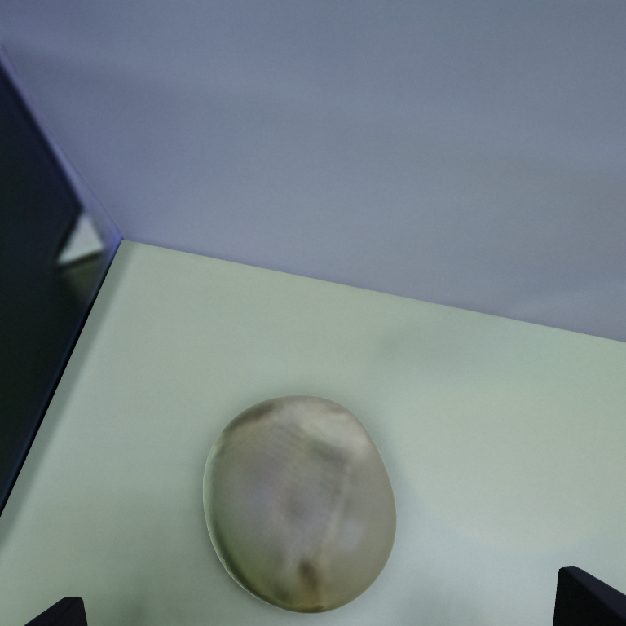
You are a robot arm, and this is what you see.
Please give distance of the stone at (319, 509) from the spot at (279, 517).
10 millimetres
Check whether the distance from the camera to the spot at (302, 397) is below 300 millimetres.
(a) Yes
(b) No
(a)
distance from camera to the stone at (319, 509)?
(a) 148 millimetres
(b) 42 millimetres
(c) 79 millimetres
(a)
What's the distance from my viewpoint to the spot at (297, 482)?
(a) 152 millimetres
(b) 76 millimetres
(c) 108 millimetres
(a)
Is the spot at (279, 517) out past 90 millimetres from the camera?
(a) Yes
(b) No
(a)
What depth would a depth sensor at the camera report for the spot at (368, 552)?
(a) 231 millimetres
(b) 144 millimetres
(b)
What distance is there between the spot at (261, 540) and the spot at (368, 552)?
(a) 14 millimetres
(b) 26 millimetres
(b)
